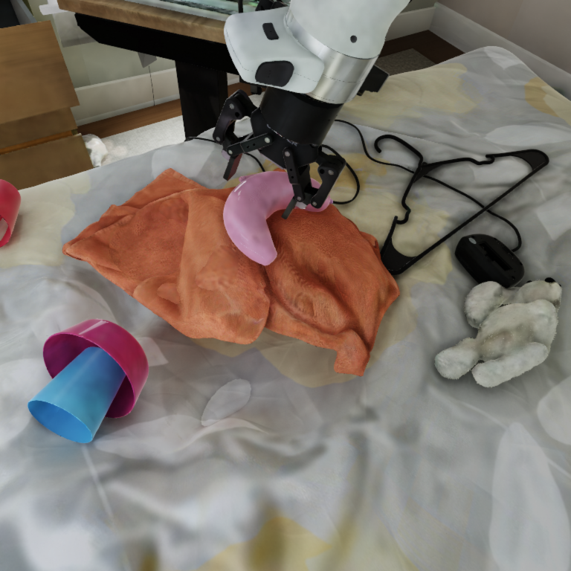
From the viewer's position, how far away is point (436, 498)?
0.49m

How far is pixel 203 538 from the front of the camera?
452mm

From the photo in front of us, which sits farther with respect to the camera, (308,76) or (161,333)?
(161,333)

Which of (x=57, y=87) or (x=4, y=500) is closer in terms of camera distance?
(x=4, y=500)

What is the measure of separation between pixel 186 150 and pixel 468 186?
1.610 ft

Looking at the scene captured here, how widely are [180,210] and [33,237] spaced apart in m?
0.21

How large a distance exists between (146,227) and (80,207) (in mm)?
130

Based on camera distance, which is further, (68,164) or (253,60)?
(68,164)

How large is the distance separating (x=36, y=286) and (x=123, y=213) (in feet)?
0.52

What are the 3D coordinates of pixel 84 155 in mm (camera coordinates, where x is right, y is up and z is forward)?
(-702, 456, 1595)

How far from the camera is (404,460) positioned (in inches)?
20.11

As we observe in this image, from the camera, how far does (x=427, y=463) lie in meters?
0.51

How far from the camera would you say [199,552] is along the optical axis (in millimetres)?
447

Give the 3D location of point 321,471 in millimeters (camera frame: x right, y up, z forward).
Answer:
(39, -200, 492)

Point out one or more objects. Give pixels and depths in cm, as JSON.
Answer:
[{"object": "orange cloth", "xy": [166, 242], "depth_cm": 67.3}, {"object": "black hanger", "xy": [401, 261], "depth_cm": 67.0}, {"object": "white plush bear", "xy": [514, 334], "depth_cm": 55.6}, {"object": "pink curved toy", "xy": [262, 200], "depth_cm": 54.5}, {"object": "blue container", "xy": [76, 415], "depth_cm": 46.0}]

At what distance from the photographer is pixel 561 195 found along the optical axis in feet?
2.52

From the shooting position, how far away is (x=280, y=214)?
1.931 ft

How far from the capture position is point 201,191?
716mm
